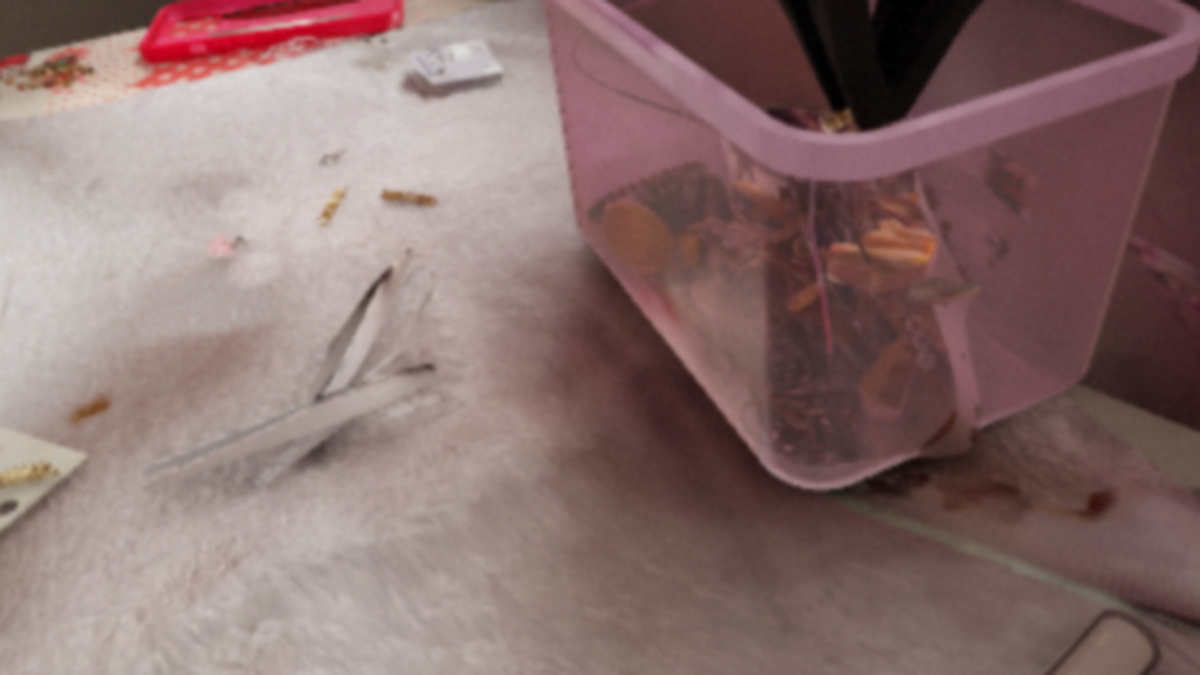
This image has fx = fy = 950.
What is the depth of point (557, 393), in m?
0.288
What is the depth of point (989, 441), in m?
0.260
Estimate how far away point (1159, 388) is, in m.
0.282
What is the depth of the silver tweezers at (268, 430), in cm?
25.6
